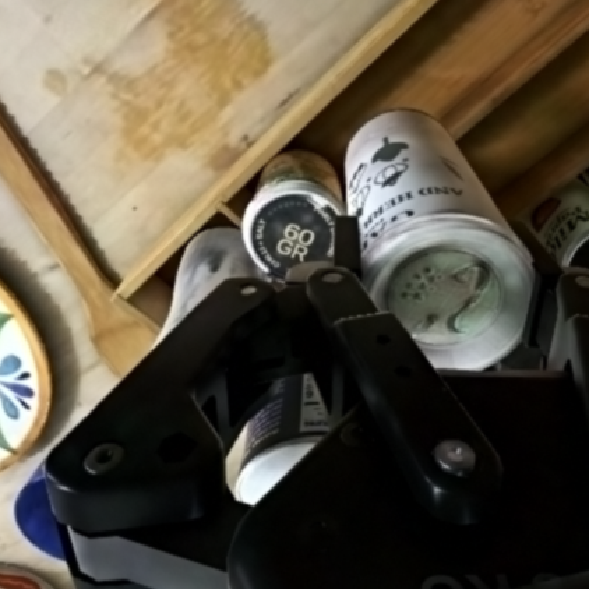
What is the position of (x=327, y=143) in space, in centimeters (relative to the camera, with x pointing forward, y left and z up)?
(33.0, -2.1, 9.6)

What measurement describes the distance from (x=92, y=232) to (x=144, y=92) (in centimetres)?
10.7

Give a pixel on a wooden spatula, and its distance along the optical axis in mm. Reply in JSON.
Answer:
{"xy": [116, 335], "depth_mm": 421}

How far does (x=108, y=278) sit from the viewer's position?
1.324ft

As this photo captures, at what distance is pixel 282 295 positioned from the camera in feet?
0.417

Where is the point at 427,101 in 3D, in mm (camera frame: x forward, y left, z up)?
(312, -81, 118)

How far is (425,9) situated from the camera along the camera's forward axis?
0.817 feet

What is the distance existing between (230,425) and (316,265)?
0.145 ft

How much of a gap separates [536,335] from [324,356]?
0.056 meters

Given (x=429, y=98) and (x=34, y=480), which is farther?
(x=34, y=480)

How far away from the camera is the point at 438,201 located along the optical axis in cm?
13.6

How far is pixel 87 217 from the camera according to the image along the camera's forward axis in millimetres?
379

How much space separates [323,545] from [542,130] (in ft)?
1.037

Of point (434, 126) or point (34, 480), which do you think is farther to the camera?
point (34, 480)

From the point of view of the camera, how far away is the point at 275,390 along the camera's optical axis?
12.9cm

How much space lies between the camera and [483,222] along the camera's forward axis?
12.8 cm

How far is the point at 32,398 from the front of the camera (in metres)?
0.443
